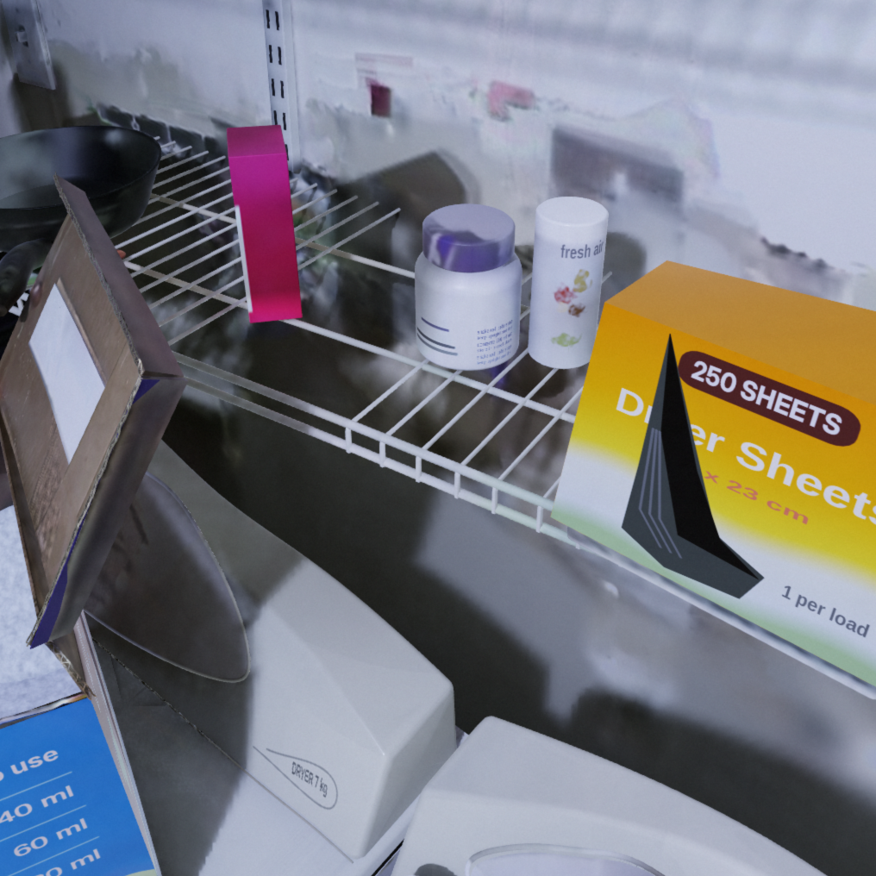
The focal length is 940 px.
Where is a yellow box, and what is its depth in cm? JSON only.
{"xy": [726, 434], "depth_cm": 41.6}
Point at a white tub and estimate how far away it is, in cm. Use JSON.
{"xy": [489, 314], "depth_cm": 64.1}
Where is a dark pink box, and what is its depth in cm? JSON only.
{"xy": [253, 188], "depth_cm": 66.6}
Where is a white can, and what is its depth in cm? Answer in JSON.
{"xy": [566, 290], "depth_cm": 63.4}
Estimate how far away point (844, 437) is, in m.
0.38
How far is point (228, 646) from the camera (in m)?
0.74
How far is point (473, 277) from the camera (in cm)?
63.1
